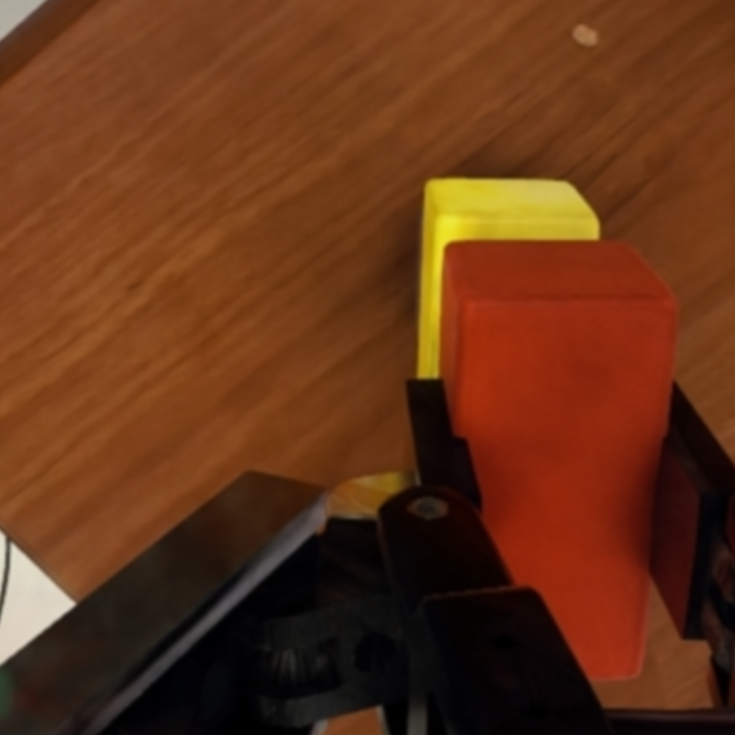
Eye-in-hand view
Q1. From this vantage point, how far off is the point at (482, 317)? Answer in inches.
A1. approximately 5.6 inches

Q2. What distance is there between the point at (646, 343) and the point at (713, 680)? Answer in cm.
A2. approximately 4.2 centimeters

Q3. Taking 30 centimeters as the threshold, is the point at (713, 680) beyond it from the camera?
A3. no

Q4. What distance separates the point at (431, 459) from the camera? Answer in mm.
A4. approximately 143 millimeters

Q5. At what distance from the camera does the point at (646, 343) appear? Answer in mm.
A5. approximately 144 millimeters

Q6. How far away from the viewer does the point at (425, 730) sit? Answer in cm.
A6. approximately 10.4 centimeters

